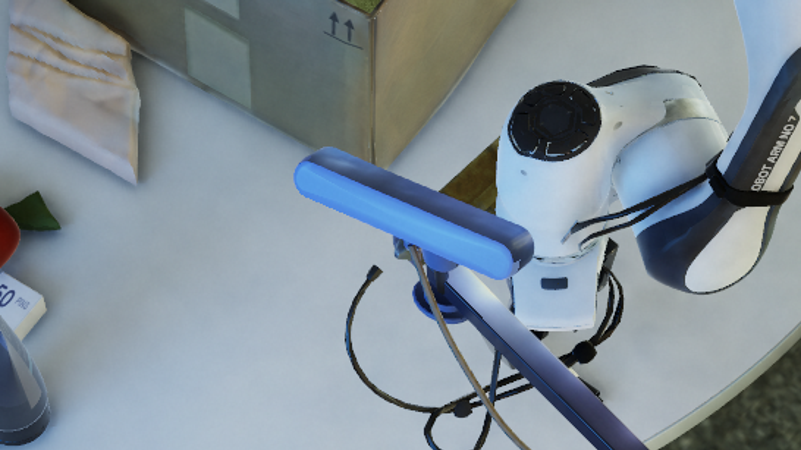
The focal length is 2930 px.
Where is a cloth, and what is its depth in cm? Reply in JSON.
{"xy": [79, 79], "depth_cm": 261.7}
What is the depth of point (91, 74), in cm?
262.1
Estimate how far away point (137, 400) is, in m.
2.503
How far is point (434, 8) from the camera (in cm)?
250.7
